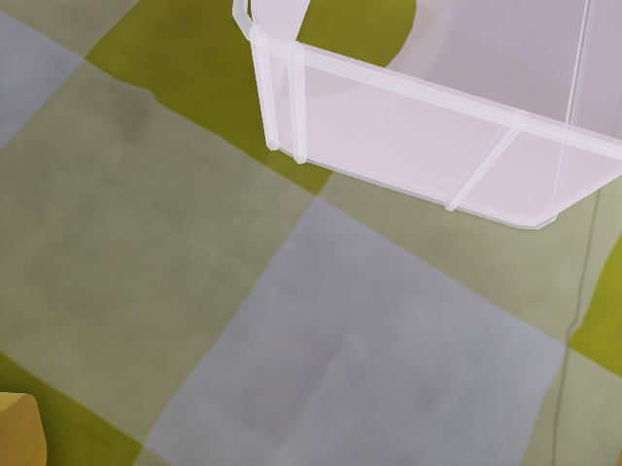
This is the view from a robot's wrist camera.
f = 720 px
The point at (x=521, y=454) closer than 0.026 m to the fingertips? nope
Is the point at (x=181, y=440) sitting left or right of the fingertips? left
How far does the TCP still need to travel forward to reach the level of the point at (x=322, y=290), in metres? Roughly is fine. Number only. 0.04
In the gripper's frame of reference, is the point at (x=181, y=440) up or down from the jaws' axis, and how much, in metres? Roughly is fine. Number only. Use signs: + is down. 0.02
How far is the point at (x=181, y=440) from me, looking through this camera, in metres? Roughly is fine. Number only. 0.12
